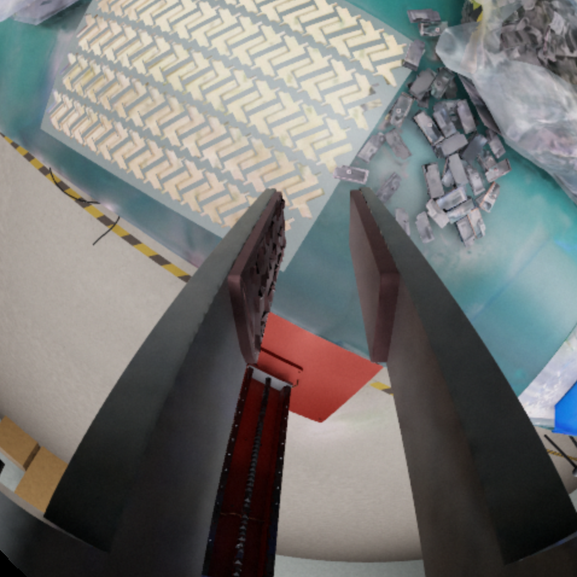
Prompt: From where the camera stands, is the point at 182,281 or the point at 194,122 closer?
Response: the point at 194,122

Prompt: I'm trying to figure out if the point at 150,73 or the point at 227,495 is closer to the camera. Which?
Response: the point at 150,73

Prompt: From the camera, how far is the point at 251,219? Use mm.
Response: about 67mm

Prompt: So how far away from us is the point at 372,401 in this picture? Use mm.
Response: about 1287mm

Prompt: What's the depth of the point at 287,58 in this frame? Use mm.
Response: about 141mm

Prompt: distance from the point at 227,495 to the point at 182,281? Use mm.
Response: about 760mm

